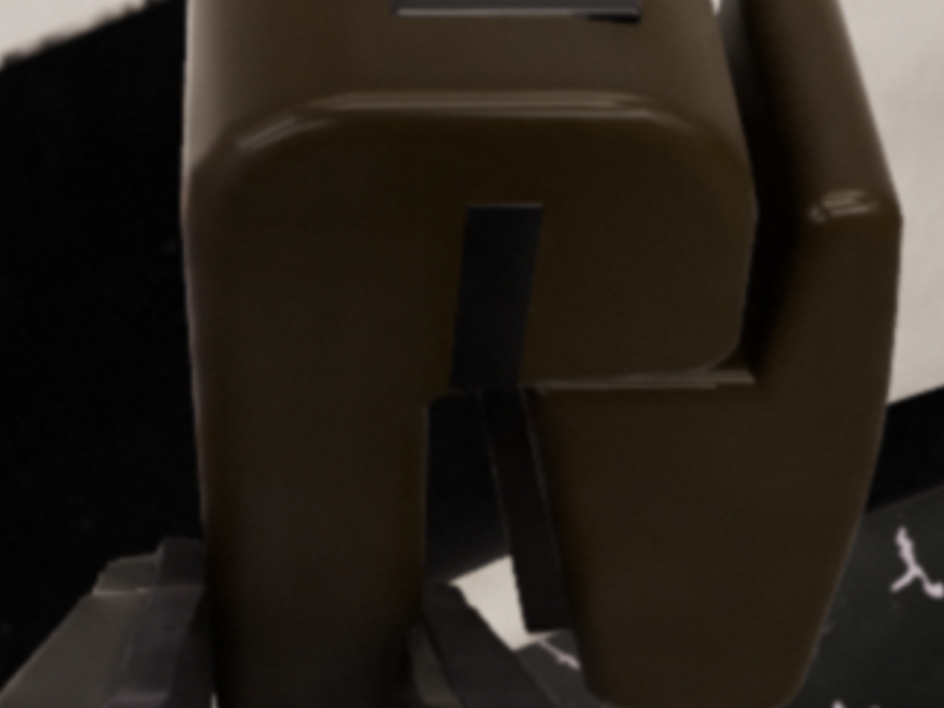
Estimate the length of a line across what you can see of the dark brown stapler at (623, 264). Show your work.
Physical size: about 3.9 cm
Endpoints: (186, 287), (899, 250)
Apparent size = sqrt((899 - 186)^2 + (287 - 250)^2) = 714 px
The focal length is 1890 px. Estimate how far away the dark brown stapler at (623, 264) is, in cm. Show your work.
Depth = focal length * physical size / apparent size = 1890 * 3.9 / 714 = 10.3 cm
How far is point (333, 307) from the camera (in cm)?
10.4
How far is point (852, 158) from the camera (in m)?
0.101
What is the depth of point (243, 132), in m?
0.095
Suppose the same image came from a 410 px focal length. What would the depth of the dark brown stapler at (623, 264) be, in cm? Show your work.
Depth = focal length * physical size / apparent size = 410 * 3.9 / 714 = 2.2 cm
